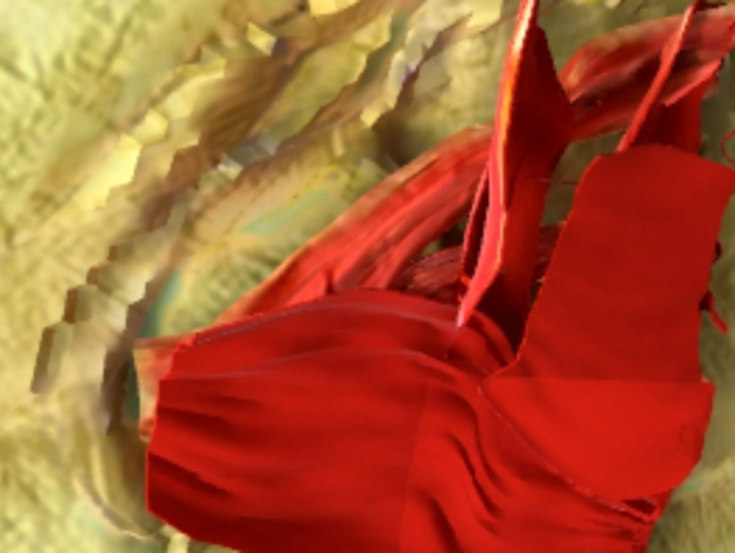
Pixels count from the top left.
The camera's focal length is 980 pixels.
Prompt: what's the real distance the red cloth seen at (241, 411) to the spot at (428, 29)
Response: approximately 9.1 centimeters

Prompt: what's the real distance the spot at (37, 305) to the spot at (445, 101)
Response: approximately 9.8 centimeters

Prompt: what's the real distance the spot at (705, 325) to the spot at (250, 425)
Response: approximately 12.1 centimeters

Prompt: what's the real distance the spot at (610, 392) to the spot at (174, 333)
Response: approximately 9.2 centimeters

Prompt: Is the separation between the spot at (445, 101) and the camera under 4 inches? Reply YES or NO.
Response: NO

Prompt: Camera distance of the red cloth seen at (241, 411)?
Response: approximately 18.9 centimeters

